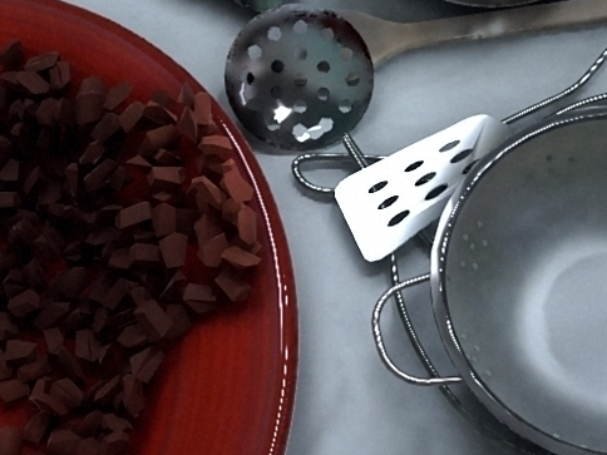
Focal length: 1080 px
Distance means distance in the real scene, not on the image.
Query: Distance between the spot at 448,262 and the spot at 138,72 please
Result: About 11.6 centimeters
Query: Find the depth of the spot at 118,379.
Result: About 29.8 centimeters
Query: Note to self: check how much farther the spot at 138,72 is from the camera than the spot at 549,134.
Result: About 4.7 centimeters
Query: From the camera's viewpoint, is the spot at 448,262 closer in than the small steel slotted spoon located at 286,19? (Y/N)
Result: Y
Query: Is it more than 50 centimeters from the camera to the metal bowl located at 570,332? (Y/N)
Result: N
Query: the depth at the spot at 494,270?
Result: About 29.4 centimeters
